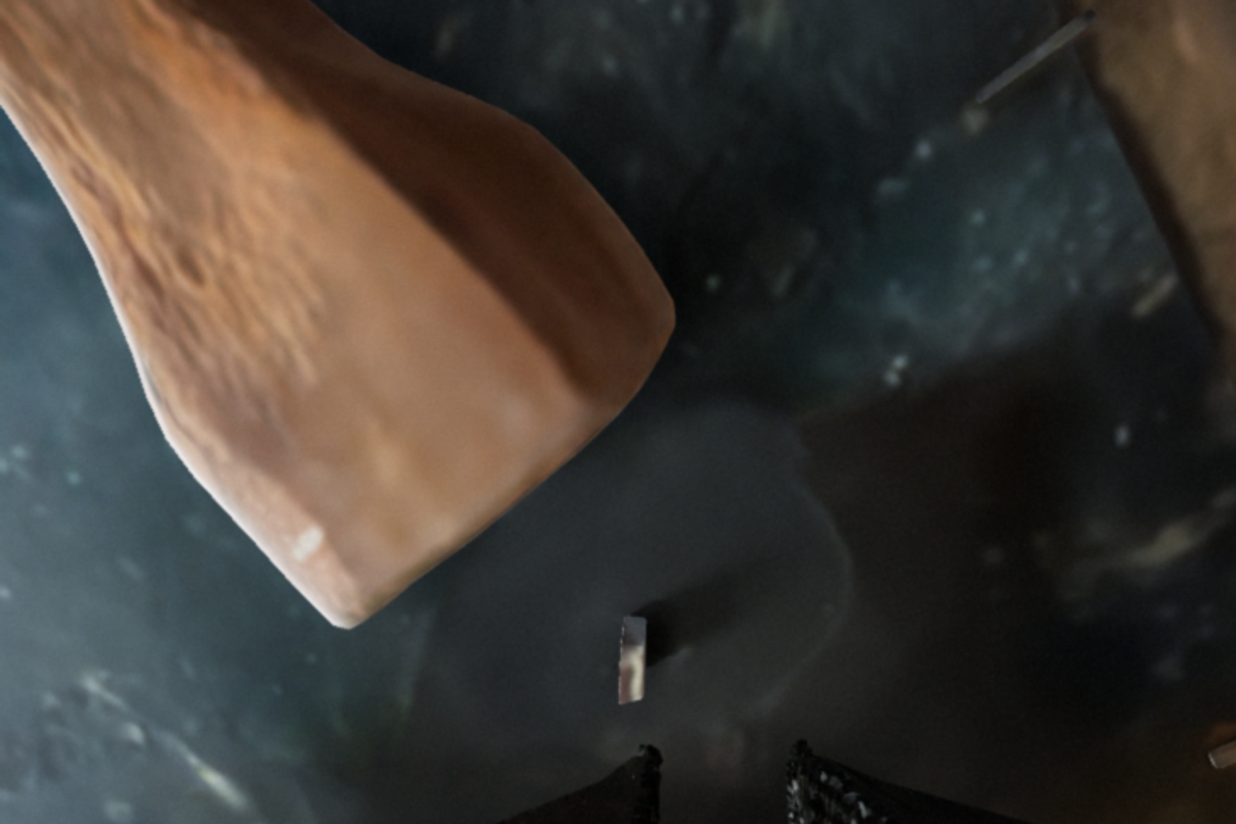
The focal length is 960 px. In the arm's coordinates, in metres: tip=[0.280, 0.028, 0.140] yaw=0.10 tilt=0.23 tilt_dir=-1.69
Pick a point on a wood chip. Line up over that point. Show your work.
Wood chip: at (1224, 758)
Where the gripper would land: (719, 581)
Error right in the picture ≈ 0.136 m
Error up in the picture ≈ -0.047 m
Picture right, in the arm's axes = (cos(yaw), sin(yaw)) = (cos(0.10), sin(0.10)) = (0.995, 0.100)
Picture up, in the arm's axes = (-sin(yaw), cos(yaw)) = (-0.100, 0.995)
Move = error right × picture right + error up × picture up = 0.136 × (0.995, 0.100) + (-0.047) × (-0.100, 0.995) = (0.140, -0.033) m
Target = tip + move = (0.280, 0.028) + (0.140, -0.033) = (0.420, -0.005) m
Length of the move = √(0.140² + (-0.033)²) = 0.144 m
Already lined up (within 0.02 m)? 0.144 ≥ 0.02, so no
